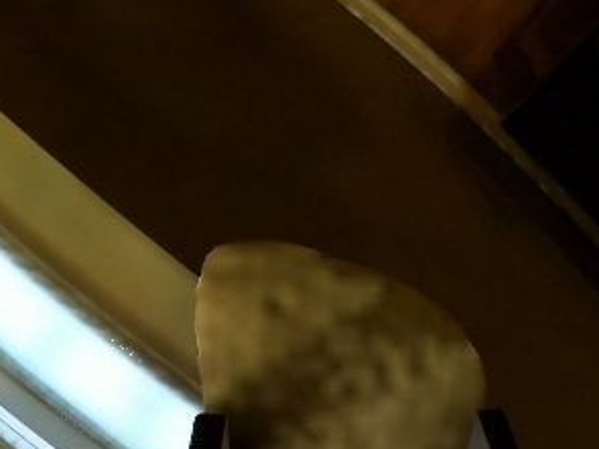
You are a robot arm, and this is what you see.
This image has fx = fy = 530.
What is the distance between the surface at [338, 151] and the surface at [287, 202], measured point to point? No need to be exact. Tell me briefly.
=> Looks like 5 in.
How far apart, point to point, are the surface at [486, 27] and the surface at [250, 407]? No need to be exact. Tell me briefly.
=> Just about 41 in.
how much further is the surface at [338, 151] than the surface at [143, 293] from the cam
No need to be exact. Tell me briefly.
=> It's 11 in deeper.
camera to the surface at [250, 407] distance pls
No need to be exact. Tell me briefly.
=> I'd estimate 4 in.
